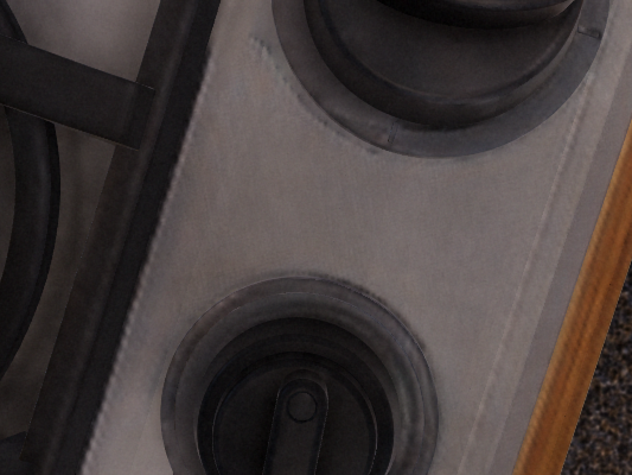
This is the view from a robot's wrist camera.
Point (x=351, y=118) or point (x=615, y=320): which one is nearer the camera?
point (x=351, y=118)
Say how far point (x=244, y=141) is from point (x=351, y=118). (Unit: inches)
0.8 inches
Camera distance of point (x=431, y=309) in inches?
4.9 inches
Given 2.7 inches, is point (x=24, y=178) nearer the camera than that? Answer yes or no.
no
